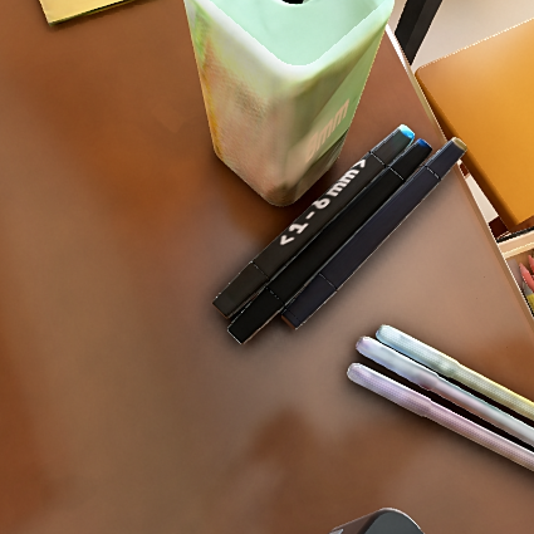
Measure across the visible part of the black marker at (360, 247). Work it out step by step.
Physical span ~ 10.8 cm
Edge pixels: (287, 322), (417, 189)
Apparent span = sqrt((417 - 287)**2 + (322 - 189)**2) = 186 px
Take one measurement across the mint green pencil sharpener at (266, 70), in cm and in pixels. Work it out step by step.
Physical span ~ 7.4 cm
Edge pixels: (198, 70), (370, 70)
Apparent span = 370 - 198 = 172 px
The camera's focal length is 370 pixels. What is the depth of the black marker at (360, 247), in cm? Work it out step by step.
Depth = focal length * physical span / apparent span = 370 * 10.8 / 186 = 21.5 cm
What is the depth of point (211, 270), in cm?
21.0
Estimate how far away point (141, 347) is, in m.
0.20
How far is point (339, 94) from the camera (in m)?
0.15
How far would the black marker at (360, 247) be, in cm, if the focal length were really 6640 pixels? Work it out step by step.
Depth = focal length * physical span / apparent span = 6640 * 10.8 / 186 = 385.5 cm
